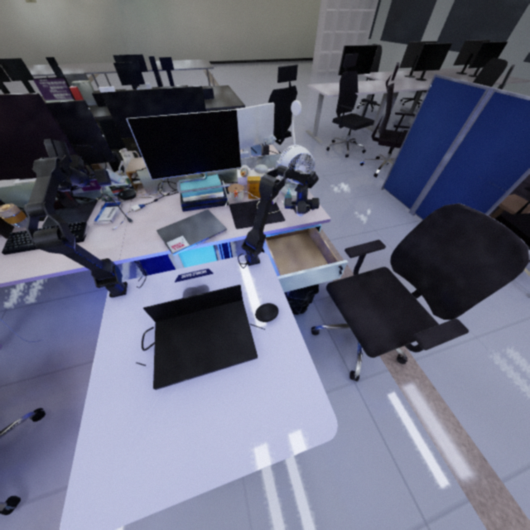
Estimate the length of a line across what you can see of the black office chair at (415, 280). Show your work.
Real size ≈ 57.1 cm
Edges: (398, 245), (445, 342)
Size in pixels = √((445 - 398)² + (342 - 245)²) = 108 px
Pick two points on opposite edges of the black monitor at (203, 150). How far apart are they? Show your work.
Real size ≈ 52.5 cm
Edges: (142, 156), (240, 148)
Size in pixels = √((240 - 142)² + (156 - 148)²) = 98 px
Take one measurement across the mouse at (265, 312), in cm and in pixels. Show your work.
Real size ≈ 9.2 cm
Edges: (255, 312), (278, 312)
Size in pixels = 278 - 255 = 23 px
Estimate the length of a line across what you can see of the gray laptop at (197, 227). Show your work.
Real size ≈ 31.5 cm
Edges: (164, 243), (216, 218)
Size in pixels = √((216 - 164)² + (243 - 218)²) = 58 px
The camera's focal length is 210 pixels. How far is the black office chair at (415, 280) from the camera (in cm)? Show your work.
Distance = focal length · real size / size in pixels = 210 · 57.1 / 108 = 111.0 cm
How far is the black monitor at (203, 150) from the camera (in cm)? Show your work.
Distance = focal length · real size / size in pixels = 210 · 52.5 / 98 = 112.5 cm
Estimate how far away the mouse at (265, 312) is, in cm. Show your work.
Distance = focal length · real size / size in pixels = 210 · 9.2 / 23 = 84.0 cm
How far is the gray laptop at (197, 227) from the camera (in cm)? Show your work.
Distance = focal length · real size / size in pixels = 210 · 31.5 / 58 = 114.1 cm
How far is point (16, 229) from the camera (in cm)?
120.0
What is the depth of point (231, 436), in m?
0.625
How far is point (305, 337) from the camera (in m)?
1.578
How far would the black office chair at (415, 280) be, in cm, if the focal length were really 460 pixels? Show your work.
Distance = focal length · real size / size in pixels = 460 · 57.1 / 108 = 243.2 cm
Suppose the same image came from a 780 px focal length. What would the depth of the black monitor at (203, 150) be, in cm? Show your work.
Distance = focal length · real size / size in pixels = 780 · 52.5 / 98 = 417.9 cm
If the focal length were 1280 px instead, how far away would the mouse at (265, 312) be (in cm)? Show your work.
Distance = focal length · real size / size in pixels = 1280 · 9.2 / 23 = 512.0 cm
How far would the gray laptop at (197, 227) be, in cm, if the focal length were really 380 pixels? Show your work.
Distance = focal length · real size / size in pixels = 380 · 31.5 / 58 = 206.4 cm
